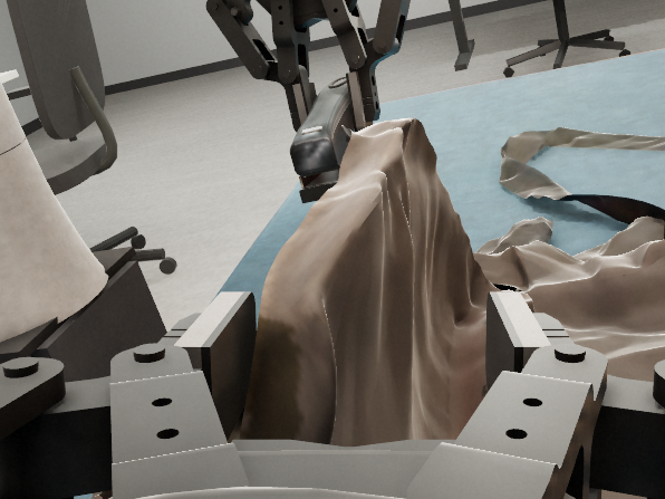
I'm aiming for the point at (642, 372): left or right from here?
right
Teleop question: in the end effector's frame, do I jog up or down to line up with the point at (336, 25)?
up
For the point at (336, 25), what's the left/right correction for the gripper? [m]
left 0.031 metres
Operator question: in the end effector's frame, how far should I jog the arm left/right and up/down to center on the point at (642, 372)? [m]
right 0.123 metres, down 0.083 metres
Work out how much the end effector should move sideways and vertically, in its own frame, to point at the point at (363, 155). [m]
left 0.005 metres, up 0.033 metres
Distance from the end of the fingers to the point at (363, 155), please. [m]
0.079 metres
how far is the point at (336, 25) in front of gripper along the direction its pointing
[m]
0.296 metres
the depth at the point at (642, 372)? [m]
0.358 metres
